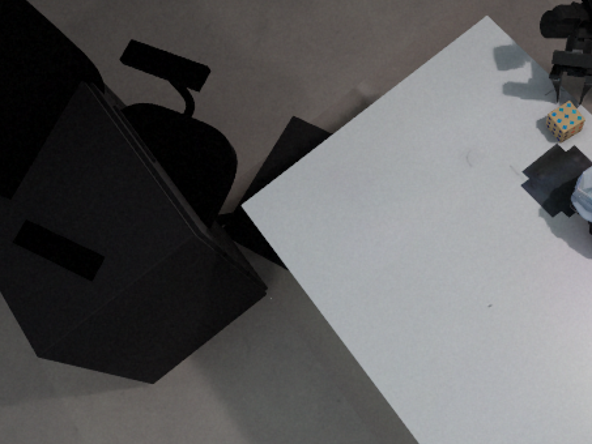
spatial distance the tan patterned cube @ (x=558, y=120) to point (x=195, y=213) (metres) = 1.01
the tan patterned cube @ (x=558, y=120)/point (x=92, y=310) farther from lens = point (x=92, y=310)
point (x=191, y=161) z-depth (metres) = 2.11
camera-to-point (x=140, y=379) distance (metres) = 2.32
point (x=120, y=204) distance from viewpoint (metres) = 1.89
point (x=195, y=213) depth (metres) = 2.04
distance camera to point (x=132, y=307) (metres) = 1.90
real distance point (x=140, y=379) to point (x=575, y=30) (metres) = 1.66
